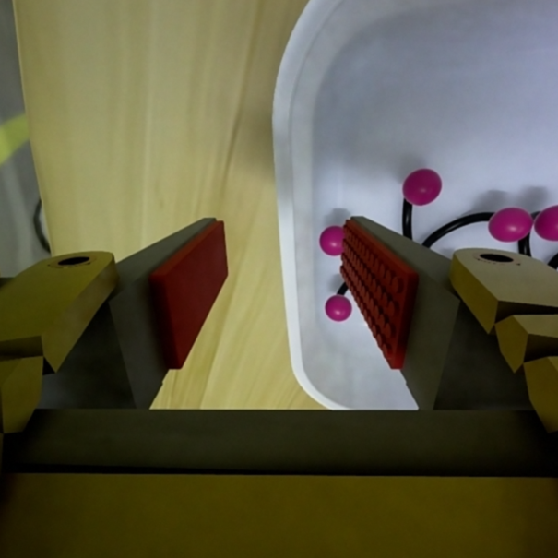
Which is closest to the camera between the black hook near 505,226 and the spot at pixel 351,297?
the black hook near 505,226

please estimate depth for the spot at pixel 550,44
approximately 14.2 centimetres

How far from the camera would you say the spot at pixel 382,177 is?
approximately 18.9 centimetres

